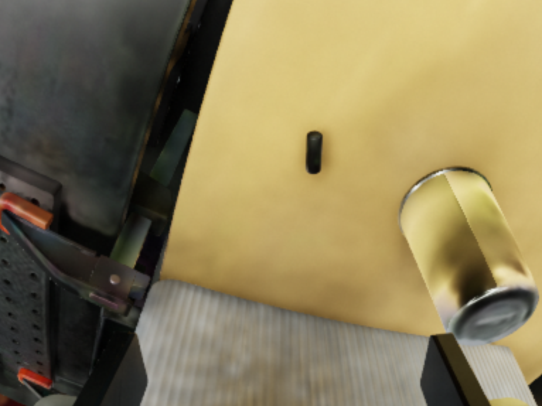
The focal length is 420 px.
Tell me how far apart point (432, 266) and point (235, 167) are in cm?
12.4

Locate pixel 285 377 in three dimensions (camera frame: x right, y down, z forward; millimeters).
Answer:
(9, 118, 271)

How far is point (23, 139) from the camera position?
22.0 centimetres

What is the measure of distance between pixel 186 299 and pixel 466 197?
198 millimetres

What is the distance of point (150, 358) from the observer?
24.6cm

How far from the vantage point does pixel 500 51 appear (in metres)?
0.195

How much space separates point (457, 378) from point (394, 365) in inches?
9.30

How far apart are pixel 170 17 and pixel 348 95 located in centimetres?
10.0

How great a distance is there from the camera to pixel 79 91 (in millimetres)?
200

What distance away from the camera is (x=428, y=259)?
0.218 m

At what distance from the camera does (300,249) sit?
284mm

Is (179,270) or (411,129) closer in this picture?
(411,129)

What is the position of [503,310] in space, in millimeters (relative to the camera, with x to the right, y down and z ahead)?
(113, 56, 183)

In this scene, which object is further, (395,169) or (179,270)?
(179,270)

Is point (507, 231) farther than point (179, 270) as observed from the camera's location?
No

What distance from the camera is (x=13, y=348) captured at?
1.166ft

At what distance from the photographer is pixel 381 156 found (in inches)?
9.36

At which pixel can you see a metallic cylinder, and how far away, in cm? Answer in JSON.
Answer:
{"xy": [469, 265], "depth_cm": 19.0}
